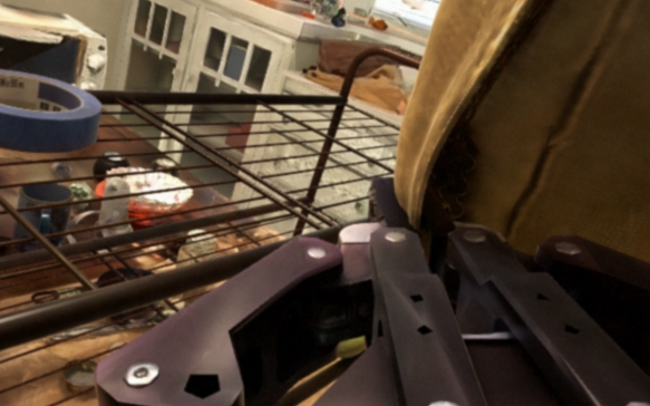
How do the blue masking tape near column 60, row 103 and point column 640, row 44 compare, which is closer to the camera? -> point column 640, row 44
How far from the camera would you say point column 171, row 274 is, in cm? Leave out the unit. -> 28
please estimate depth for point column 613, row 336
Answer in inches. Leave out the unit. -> 5
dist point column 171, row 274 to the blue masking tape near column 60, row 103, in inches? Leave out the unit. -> 9
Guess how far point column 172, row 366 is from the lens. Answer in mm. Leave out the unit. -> 84
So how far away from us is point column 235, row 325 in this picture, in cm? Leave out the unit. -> 9
